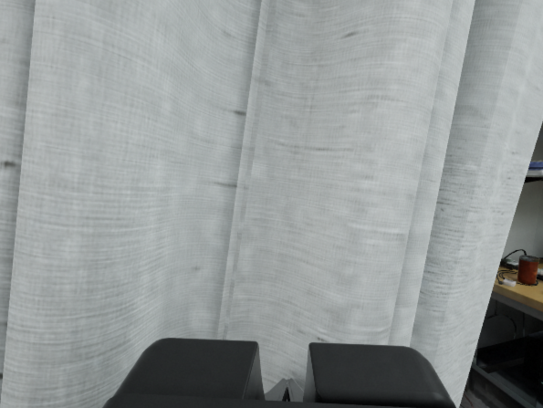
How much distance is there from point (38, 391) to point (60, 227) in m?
0.057

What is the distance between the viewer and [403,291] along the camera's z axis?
145 millimetres

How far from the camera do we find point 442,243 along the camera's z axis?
0.678 ft

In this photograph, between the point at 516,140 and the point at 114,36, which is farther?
the point at 516,140

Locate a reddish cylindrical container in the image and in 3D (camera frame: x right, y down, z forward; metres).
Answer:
(526,265), at (1.400, 0.337, 1.407)

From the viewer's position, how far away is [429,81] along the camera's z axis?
0.118 metres

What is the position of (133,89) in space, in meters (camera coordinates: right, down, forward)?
(-0.044, -0.037, 0.088)

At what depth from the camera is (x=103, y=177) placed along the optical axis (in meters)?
0.087

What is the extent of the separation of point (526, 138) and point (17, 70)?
0.334 m

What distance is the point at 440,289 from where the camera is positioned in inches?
8.27

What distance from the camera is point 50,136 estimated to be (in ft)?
0.265

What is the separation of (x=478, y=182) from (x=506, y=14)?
11.7 cm

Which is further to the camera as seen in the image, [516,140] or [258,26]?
[516,140]

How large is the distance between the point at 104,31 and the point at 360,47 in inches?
3.96

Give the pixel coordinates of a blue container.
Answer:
(542,163)

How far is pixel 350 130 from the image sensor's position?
12.3 cm

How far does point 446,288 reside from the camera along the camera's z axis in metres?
0.210

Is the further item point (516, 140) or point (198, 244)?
point (516, 140)

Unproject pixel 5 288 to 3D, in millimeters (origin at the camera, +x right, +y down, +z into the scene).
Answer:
(-92, 30, 95)
